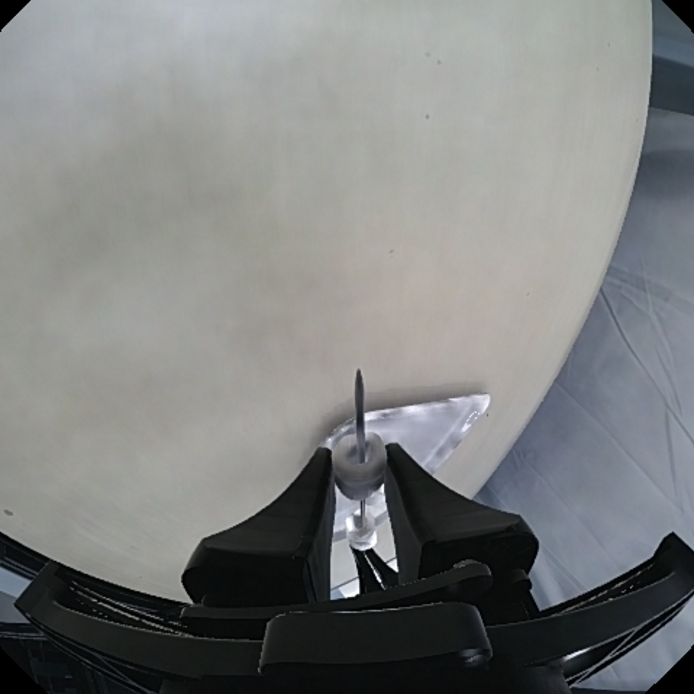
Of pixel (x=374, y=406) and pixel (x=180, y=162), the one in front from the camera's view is pixel (x=180, y=162).
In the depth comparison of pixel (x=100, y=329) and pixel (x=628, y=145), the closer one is pixel (x=100, y=329).
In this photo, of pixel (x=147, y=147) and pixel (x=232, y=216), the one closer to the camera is pixel (x=147, y=147).
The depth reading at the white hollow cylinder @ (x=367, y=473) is 0.093m.
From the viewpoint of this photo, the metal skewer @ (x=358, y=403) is 0.080m away.
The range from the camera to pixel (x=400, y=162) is 0.114m.
